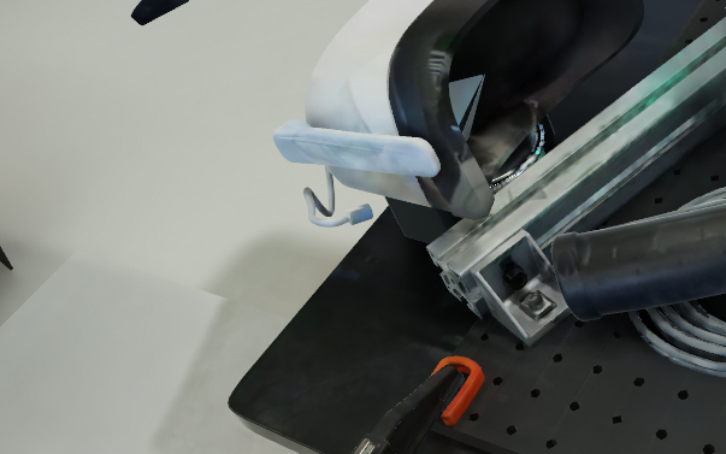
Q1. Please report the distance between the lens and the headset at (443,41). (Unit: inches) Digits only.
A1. 24.5

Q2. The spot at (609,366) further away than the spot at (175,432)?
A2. No

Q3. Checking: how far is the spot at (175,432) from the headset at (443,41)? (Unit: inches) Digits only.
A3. 52.0

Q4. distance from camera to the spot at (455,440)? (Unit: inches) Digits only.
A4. 24.4

